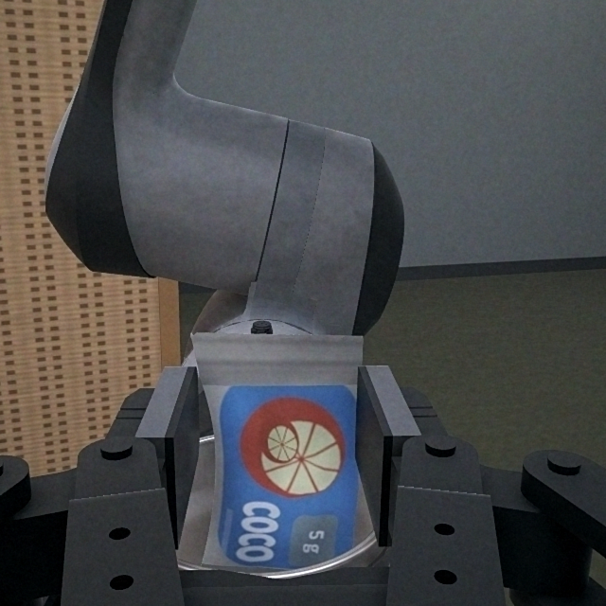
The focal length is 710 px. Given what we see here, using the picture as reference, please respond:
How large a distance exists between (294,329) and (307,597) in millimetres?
256

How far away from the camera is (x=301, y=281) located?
0.35 m

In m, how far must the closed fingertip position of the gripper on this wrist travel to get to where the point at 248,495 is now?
0.02

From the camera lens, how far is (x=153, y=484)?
0.10m

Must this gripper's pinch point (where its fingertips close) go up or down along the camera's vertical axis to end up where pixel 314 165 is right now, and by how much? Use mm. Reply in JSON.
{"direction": "up", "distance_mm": 91}

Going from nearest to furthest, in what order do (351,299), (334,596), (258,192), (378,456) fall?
(334,596)
(378,456)
(258,192)
(351,299)

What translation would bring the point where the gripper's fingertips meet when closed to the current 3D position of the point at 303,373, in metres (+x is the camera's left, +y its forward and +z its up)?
(-0.006, 0.001, 0.010)

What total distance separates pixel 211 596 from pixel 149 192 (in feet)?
0.87

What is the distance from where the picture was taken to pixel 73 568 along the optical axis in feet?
0.25

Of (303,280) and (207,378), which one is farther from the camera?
(303,280)

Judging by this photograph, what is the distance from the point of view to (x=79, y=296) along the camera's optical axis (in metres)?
1.15

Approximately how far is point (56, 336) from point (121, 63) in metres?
0.91

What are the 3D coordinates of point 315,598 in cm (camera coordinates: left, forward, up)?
(-0.1, 8.1, -3.4)

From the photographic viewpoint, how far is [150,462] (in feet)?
0.36

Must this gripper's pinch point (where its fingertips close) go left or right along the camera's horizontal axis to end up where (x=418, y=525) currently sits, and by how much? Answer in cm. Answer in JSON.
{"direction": "right", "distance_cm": 2.0}

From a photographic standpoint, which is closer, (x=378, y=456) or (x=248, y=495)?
(x=378, y=456)

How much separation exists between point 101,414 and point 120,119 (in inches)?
38.35

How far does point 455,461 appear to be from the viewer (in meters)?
0.11

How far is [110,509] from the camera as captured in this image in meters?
0.09

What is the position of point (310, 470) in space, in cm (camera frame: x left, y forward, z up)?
(-0.2, 15.6, -3.7)

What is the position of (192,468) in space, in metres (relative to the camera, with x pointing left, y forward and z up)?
(0.023, 0.147, -0.034)

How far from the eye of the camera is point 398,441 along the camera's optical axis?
0.12 m

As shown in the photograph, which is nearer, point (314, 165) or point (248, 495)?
point (248, 495)

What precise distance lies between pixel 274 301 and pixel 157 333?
2.930ft

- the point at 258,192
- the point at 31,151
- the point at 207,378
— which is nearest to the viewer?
the point at 207,378

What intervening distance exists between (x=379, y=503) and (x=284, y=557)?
0.159 feet

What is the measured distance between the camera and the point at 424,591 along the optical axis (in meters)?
0.07
